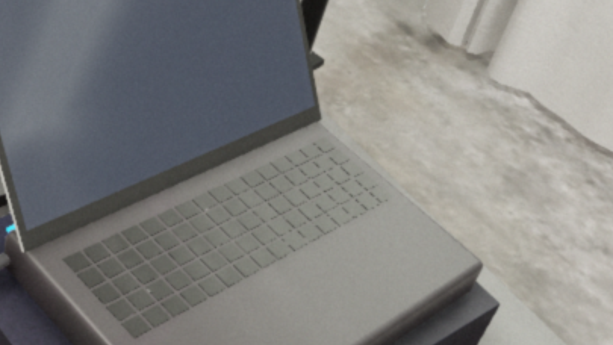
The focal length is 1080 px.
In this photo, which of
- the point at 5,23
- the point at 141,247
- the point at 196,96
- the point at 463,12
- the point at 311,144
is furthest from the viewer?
the point at 463,12

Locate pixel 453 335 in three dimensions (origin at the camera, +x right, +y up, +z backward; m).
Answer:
(0.129, -0.143, -0.951)

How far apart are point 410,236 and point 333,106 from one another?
170.2 cm

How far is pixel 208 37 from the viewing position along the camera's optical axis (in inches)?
37.10

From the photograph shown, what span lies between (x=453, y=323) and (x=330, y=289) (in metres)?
0.133

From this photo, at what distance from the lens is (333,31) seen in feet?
9.491

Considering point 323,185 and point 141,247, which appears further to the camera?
point 323,185

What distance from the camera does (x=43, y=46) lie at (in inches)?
32.63

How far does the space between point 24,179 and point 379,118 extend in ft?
6.182

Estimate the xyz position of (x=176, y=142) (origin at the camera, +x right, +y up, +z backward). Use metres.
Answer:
(-0.112, 0.025, -0.929)

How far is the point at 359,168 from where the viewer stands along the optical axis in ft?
3.322

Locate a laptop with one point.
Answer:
(130, 168)

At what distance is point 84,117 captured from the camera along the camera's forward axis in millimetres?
861

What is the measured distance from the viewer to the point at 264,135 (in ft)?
3.284

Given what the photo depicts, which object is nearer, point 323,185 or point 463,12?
point 323,185

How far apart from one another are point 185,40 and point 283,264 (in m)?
0.210

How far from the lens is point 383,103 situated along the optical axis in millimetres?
2717

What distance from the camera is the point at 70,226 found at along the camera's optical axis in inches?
33.95
